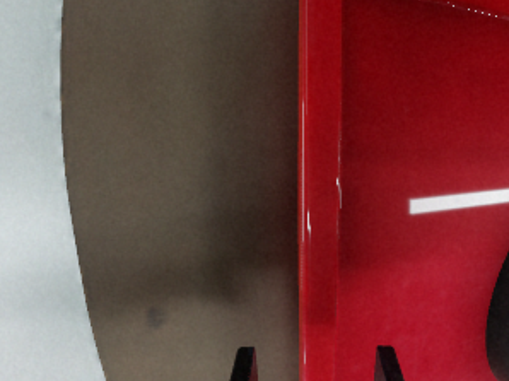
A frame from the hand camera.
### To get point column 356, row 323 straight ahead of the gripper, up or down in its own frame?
down

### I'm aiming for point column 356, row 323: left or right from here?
right

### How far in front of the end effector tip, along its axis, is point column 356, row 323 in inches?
around 2.2 inches

